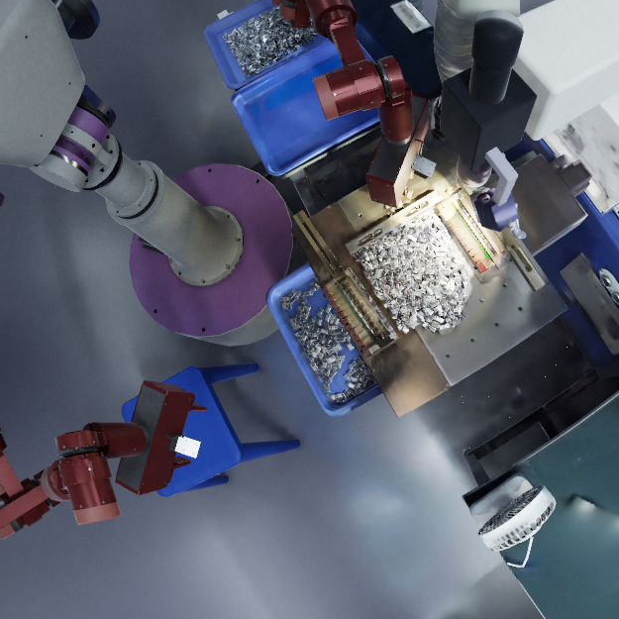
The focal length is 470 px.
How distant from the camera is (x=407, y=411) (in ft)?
2.49

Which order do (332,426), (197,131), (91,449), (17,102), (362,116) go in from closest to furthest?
(91,449), (17,102), (362,116), (332,426), (197,131)

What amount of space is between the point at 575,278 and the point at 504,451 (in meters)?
0.65

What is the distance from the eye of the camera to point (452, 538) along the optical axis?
4.593 feet

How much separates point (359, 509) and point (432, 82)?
4.292ft

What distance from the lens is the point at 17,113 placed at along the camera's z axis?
55.6cm

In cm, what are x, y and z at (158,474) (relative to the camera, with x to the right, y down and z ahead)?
(-22.6, 25.1, 65.4)

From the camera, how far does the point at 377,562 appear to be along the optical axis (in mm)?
1439

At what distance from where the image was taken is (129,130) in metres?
1.97

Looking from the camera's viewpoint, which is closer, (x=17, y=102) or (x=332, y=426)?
(x=17, y=102)

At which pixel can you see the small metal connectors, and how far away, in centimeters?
(311,343), 88.2 centimeters

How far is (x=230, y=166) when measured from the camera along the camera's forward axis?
1.44 meters

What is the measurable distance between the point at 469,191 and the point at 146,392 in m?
0.63

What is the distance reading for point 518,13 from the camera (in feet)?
1.37

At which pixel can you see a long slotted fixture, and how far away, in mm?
(485, 257), 756 mm

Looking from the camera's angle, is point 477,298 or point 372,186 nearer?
point 372,186

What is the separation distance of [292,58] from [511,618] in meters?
1.85

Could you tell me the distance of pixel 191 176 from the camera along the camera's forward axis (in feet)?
4.80

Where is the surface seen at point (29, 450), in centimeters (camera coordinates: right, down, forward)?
(-125.3, 66.7, 180.2)
